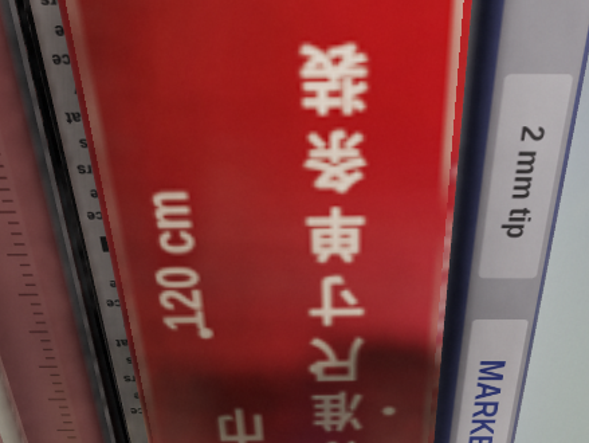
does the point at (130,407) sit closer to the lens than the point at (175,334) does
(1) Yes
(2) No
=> 2
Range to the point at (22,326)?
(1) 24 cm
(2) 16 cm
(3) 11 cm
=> 2
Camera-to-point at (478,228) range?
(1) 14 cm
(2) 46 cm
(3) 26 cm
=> 1
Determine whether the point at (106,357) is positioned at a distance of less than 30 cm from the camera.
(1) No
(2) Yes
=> 2
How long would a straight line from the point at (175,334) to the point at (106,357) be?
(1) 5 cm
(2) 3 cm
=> 1
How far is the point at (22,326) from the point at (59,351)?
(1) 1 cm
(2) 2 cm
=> 1
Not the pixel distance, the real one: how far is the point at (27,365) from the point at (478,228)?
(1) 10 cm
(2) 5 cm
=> 1
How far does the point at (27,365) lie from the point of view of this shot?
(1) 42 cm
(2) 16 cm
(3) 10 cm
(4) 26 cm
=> 2
